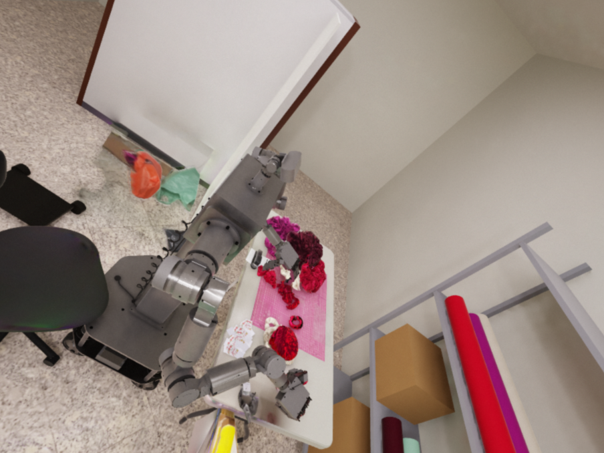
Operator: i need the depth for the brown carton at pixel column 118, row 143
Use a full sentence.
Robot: Along the camera's viewing axis, the brown carton at pixel column 118, row 143 is 8.3 ft out.
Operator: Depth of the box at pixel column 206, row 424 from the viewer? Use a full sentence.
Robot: The box at pixel column 206, row 424 has a depth from the camera of 3.8 ft.
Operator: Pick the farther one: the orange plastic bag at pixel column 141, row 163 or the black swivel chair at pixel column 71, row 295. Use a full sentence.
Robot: Checking the orange plastic bag at pixel column 141, row 163 against the black swivel chair at pixel column 71, row 295, the farther from the camera turns out to be the orange plastic bag.
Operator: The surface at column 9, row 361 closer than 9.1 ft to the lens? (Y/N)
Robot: Y
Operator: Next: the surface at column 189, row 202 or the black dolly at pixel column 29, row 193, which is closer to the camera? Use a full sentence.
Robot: Between the black dolly at pixel column 29, row 193 and the surface at column 189, row 202, the nearer to the camera turns out to be the black dolly at pixel column 29, row 193.
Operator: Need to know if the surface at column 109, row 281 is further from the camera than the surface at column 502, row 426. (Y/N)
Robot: Y
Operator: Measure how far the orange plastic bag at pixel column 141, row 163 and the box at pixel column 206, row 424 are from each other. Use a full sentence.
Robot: The distance separating the orange plastic bag at pixel column 141, row 163 and the box at pixel column 206, row 424 is roughly 6.5 ft.
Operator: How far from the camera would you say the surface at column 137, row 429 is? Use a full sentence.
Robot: The distance from the camera to the surface at column 137, row 429 is 5.0 ft.
